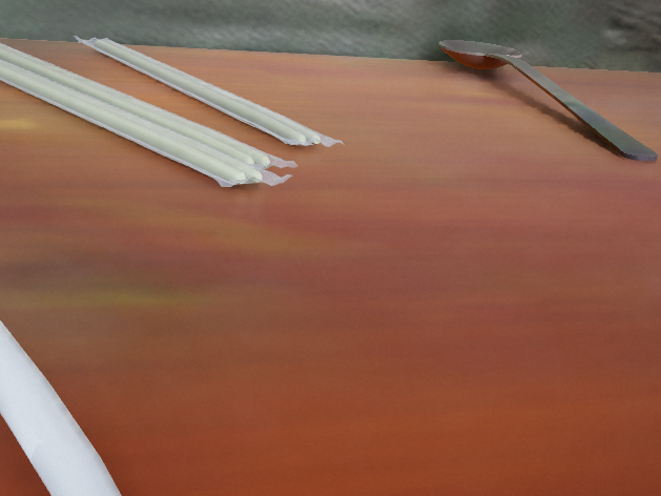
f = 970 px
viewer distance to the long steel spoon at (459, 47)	504 mm
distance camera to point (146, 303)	145 mm
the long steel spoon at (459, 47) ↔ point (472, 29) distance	35 mm
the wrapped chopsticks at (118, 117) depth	257 mm
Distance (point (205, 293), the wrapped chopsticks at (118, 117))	119 mm
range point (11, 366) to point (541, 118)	297 mm
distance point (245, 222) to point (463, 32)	371 mm
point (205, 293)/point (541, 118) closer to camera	point (205, 293)
